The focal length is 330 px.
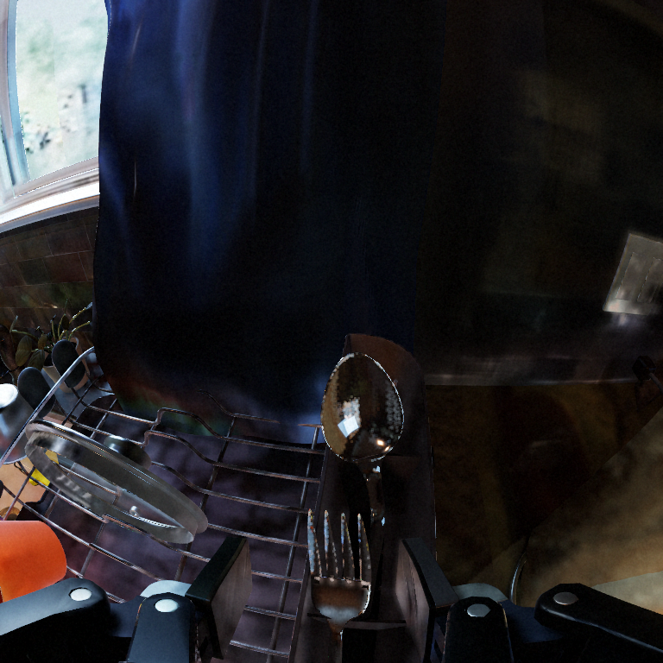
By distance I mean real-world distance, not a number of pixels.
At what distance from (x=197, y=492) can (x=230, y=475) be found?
0.134 feet

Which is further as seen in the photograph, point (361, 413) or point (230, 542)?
point (361, 413)

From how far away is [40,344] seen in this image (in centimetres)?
33.4

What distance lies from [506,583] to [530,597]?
0.032 meters

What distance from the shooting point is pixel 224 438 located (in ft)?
0.986

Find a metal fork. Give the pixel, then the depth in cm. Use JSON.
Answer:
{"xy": [331, 591], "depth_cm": 11.6}

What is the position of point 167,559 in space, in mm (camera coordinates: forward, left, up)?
(230, 153, -212)

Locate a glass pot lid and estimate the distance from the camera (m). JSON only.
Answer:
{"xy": [97, 483], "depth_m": 0.213}

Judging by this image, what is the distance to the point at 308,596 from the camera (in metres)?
0.116

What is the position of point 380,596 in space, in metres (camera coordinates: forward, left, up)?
(0.182, -0.035, -0.189)

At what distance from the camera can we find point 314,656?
0.370 ft

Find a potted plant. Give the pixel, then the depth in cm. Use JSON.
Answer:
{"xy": [40, 355], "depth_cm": 34.6}

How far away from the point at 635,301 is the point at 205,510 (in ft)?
1.880

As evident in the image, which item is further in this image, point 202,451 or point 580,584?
point 202,451

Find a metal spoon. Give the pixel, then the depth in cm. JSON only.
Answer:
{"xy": [367, 432], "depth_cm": 18.8}

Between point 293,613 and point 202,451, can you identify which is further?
point 202,451

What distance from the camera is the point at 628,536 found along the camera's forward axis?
0.110 metres

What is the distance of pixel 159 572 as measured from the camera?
218 mm

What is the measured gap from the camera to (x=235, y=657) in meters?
0.164

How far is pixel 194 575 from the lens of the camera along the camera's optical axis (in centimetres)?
22.2

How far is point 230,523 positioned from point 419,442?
7.99 inches
